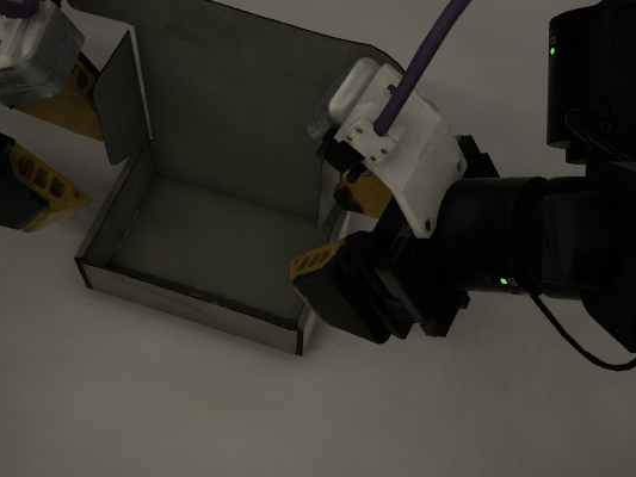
Which is the closer of the two, pixel (244, 412) or pixel (255, 35)?
=> pixel (255, 35)
What's the range from the camera to pixel (30, 93)? Use centimetres. Digits only.
=> 40.0
I'm wondering how far pixel (610, 134) is from pixel (244, 412). Use centimetres. Digits only.
=> 28.9
